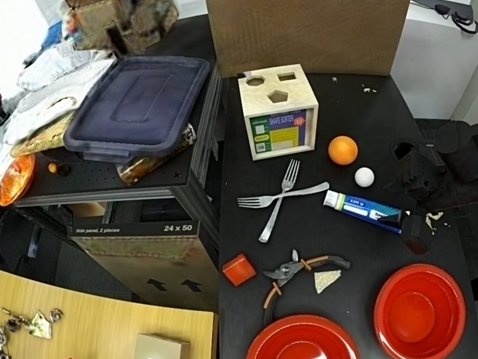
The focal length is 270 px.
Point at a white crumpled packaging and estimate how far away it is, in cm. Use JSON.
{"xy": [58, 65], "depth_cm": 42.9}
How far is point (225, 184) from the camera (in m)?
0.566
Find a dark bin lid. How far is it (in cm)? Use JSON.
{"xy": [148, 97], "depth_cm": 52.5}
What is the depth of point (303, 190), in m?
0.541
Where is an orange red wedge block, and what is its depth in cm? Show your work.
Pixel: (240, 272)
Endpoints: (231, 260), (245, 280)
Apparent size = √((245 - 231)² + (280 - 260)²) = 24 px
Actual size ≈ 4.3 cm
Depth = focal length · actual size / apparent size = 270 · 4.3 / 24 = 48.4 cm
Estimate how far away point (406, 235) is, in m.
0.349
